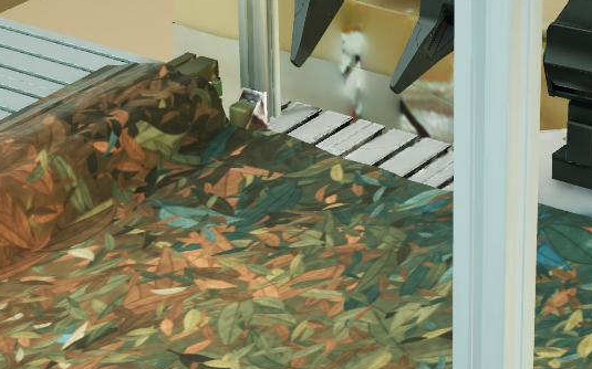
Query: What's the camera depth reading for the point at <188, 38>? Tell me briefly.
Result: Looks like 8.8 ft.
Query: Identify whichever of the point at <361, 102> and the point at <423, 223> lies farther from the camera. Tell me briefly.
Result: The point at <361, 102>, by depth.
Query: Quick check: how far is the point at <30, 190> from the point at <361, 102>? Tell me briefly.
Result: Roughly 2.5 ft in a straight line.
Query: Is the point at <194, 13> or the point at <589, 230> the nearer one? Tell me briefly.
Result: It looks like the point at <589, 230> is nearer.
